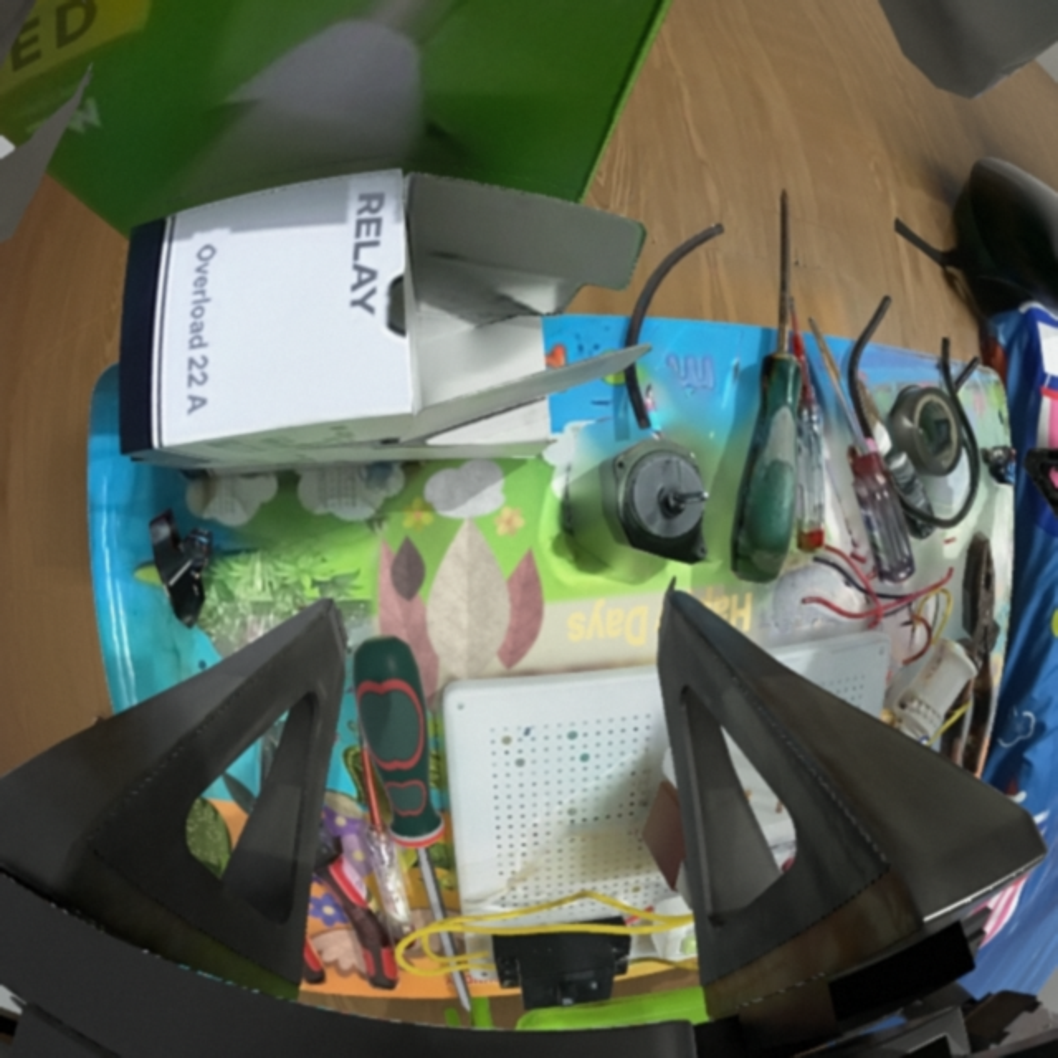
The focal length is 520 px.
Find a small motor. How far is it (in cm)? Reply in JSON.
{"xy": [652, 521], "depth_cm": 20.6}
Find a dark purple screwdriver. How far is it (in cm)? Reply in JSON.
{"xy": [875, 495], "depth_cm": 22.9}
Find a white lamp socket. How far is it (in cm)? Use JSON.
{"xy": [923, 705], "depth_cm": 23.3}
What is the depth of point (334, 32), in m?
0.09
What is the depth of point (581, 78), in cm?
12.1
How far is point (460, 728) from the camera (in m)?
0.21
